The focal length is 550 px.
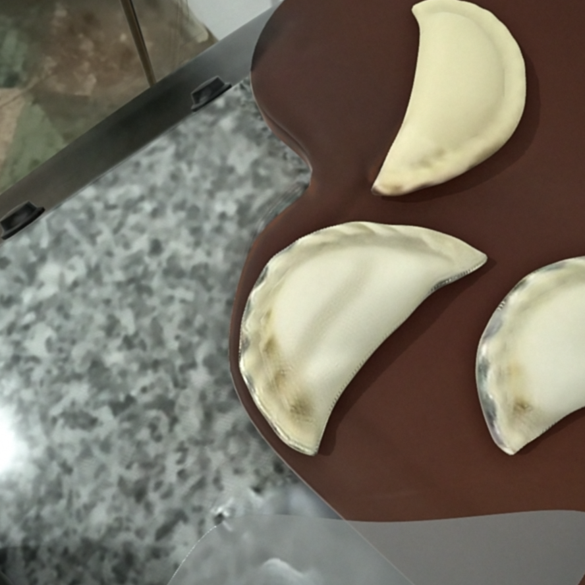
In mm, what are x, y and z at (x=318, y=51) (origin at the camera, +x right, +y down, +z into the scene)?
(12, -111, 250)

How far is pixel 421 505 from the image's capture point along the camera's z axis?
7.60 inches

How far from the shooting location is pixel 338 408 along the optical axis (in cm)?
20.4

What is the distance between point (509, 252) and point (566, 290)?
0.100 feet

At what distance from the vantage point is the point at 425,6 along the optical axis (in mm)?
241

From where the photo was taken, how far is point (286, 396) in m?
0.19

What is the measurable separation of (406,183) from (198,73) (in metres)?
0.35

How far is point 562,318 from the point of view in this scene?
0.19 metres

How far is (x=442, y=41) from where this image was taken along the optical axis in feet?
0.72

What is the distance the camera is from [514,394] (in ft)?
0.62

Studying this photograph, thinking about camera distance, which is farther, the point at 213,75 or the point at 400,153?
the point at 213,75

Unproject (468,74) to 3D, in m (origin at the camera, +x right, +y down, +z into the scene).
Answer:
(0.070, -0.087, 0.214)

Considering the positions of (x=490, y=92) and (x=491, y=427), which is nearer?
(x=491, y=427)

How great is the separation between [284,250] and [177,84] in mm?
367

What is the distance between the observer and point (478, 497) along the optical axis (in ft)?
0.63

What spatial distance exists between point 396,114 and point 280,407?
0.14 meters

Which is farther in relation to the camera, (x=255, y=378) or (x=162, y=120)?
(x=162, y=120)

